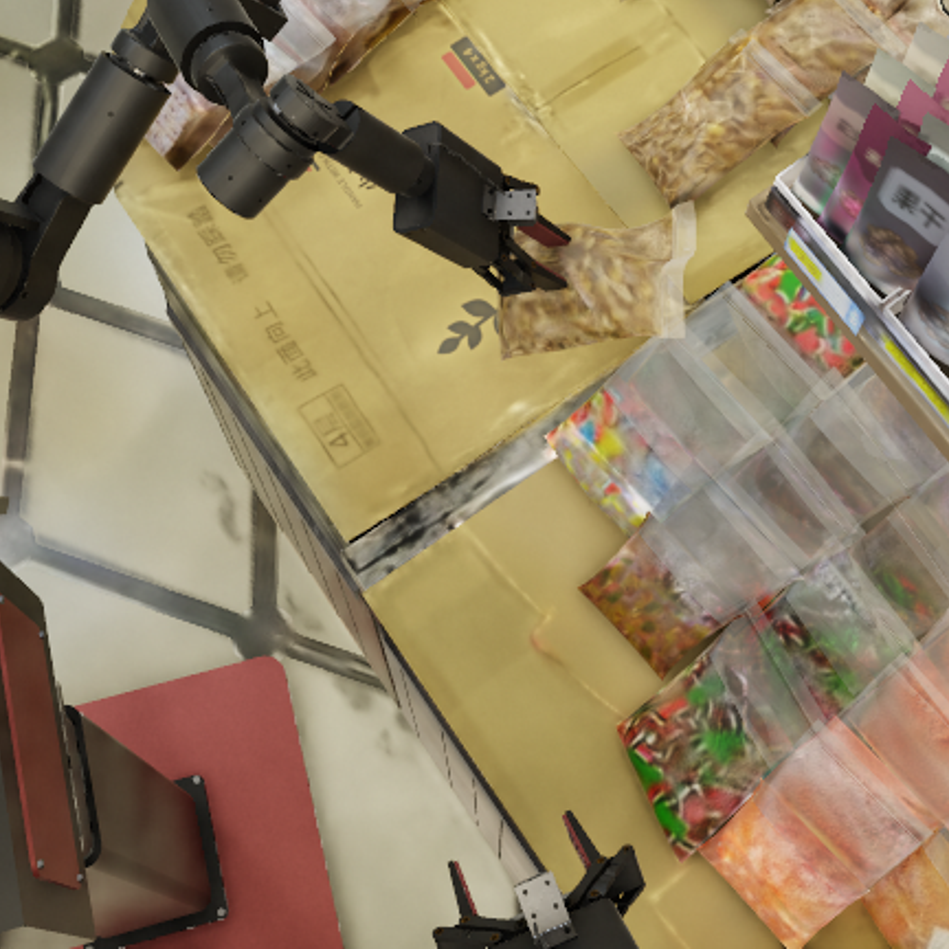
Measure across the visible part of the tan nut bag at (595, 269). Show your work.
Actual size ≈ 11.2 cm
Edges: (590, 224), (605, 340)
Apparent size = √((605 − 590)² + (340 − 224)²) = 117 px
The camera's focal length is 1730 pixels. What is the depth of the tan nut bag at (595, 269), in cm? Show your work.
Distance = focal length × actual size ÷ apparent size = 1730 × 11.2 ÷ 117 = 165.6 cm
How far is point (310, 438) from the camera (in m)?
1.78
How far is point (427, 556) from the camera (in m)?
1.73
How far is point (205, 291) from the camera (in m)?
1.84
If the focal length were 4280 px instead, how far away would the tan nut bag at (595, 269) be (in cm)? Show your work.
Distance = focal length × actual size ÷ apparent size = 4280 × 11.2 ÷ 117 = 409.7 cm
